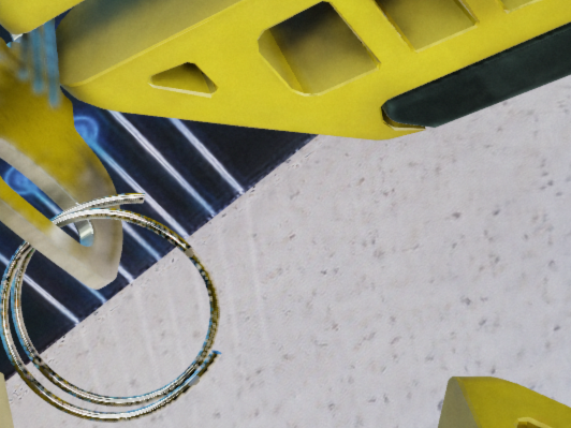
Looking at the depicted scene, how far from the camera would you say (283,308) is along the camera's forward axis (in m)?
0.532

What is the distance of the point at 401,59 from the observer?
0.124 meters

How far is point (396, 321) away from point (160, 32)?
1.235 feet

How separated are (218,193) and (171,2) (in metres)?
0.470

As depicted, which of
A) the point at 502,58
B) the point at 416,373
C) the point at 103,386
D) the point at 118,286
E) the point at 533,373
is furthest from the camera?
the point at 118,286

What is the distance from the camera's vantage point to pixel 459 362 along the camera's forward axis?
0.461 m

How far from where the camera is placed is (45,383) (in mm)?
595

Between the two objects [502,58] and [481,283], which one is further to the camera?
[481,283]

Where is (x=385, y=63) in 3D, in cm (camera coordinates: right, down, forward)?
(1.0, -1.6, 12.4)

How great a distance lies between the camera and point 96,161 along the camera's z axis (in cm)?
12.5

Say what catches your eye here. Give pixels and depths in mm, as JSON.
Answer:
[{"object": "metal split ring", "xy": [202, 370], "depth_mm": 111}]

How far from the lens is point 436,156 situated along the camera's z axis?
0.536 meters

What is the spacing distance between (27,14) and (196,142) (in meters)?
0.457

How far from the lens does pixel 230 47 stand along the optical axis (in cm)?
12.3

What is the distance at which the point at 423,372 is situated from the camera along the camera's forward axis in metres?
0.467

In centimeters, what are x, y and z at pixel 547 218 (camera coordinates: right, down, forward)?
(10.4, 0.2, 47.9)

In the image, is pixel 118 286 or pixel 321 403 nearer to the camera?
pixel 321 403
